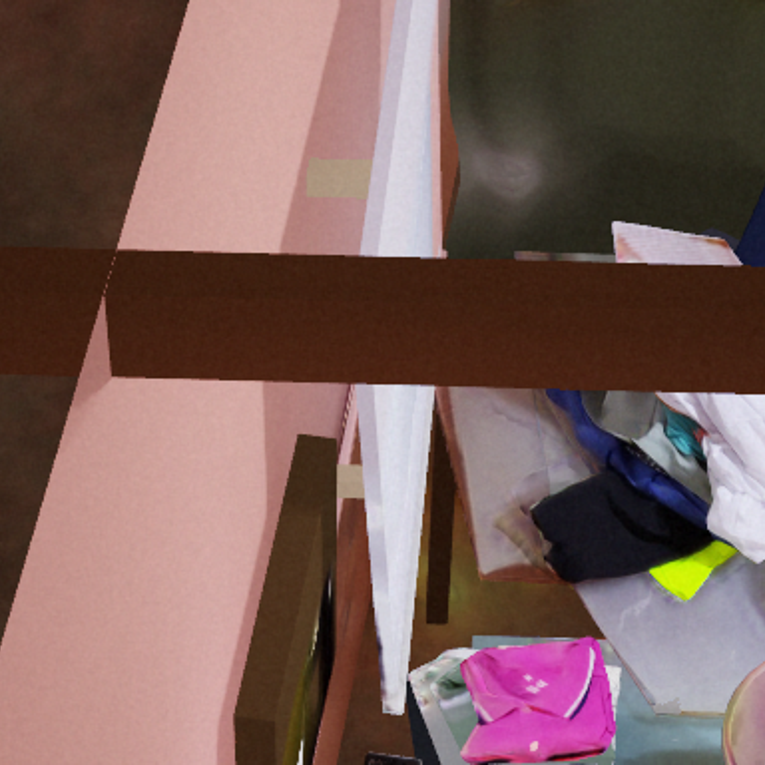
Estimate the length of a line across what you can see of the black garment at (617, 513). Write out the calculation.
True size ~ 16.3 cm
Endpoints: (603, 472), (639, 573)
Size in pixels = sqrt((639 - 603)**2 + (573 - 472)**2) = 107 px
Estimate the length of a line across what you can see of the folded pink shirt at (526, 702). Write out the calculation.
True size ~ 18.7 cm
Endpoints: (474, 706), (611, 697)
Size in pixels = sqrt((611 - 474)**2 + (706 - 697)**2) = 137 px
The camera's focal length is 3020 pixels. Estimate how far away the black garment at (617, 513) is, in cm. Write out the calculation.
Depth = focal length * true size / size in pixels = 3020 * 16.3 / 107 = 460.1 cm
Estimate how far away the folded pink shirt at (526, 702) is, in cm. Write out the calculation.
Depth = focal length * true size / size in pixels = 3020 * 18.7 / 137 = 412.2 cm
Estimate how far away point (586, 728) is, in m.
4.076
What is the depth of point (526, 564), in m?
4.379
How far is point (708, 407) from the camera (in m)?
4.277
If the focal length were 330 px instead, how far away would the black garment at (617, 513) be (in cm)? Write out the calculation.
Depth = focal length * true size / size in pixels = 330 * 16.3 / 107 = 50.3 cm
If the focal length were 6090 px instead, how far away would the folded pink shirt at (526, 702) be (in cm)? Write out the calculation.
Depth = focal length * true size / size in pixels = 6090 * 18.7 / 137 = 831.3 cm
